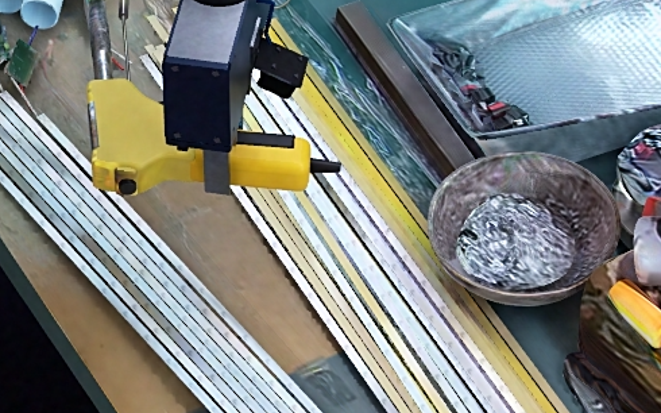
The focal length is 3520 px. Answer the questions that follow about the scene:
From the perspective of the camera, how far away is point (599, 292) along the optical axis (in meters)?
2.318

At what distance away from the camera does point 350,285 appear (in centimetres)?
238.5

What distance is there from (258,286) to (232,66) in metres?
0.252

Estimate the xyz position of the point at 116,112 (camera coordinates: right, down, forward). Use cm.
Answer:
(-14.3, -6.3, 235.1)

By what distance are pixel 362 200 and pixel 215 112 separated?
0.261 meters

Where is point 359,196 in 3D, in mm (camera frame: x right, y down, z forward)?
(20, -7, 2439)

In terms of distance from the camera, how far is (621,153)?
244.5 cm

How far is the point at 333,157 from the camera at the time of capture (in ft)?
8.085

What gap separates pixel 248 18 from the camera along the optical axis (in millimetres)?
2224

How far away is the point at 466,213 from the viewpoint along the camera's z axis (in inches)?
95.11

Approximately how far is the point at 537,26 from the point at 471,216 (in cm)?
21.3

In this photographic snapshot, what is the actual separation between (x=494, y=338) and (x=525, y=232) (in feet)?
0.273

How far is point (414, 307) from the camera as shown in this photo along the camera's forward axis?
2.369 meters

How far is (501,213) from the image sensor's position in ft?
7.871

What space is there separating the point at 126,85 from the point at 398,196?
212mm

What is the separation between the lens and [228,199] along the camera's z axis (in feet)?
8.021

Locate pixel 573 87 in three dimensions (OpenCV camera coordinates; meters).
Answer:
(0.173, -0.085, 2.514)
